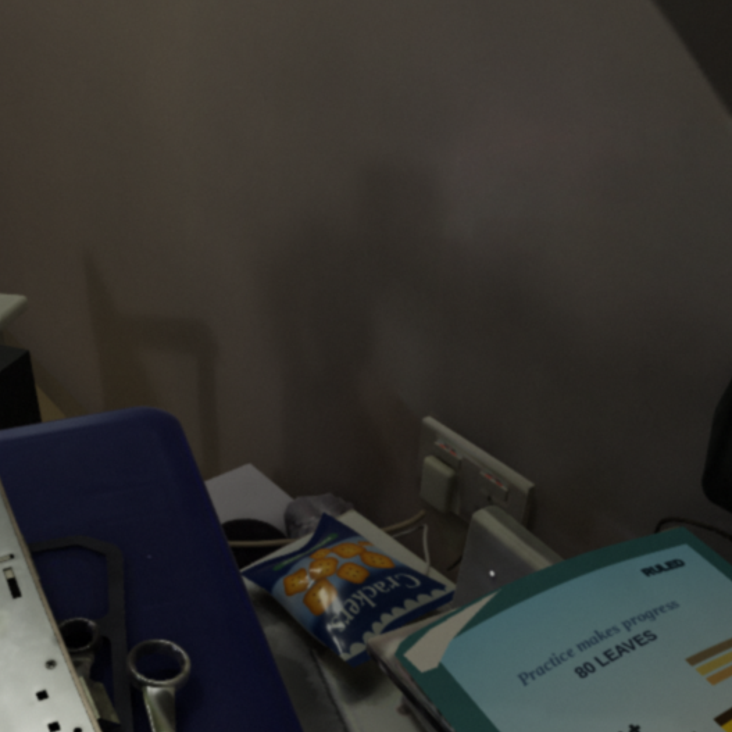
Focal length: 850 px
[request] How far is the surface at (509,620) away from the surface at (325,642), in inches? A rough figure will do. Return JSON.
[reply] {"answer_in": 11}
[request] Need depth of the blue snack bag at (382,593) from the camera. (in inches) A rough figure will do. Return JSON.
[reply] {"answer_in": 27}
[request] What is the distance between the camera and the surface at (325,642), in inches? A rough figure will do. Return JSON.
[reply] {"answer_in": 26}
[request] Depth reading at the surface at (675,588), in inches? A rough figure will do. Return JSON.
[reply] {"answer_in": 17}
[request] Of the surface at (577,617) and the surface at (352,693), which is a longer way from the camera? Return JSON.
[reply] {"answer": "surface at (352,693)"}
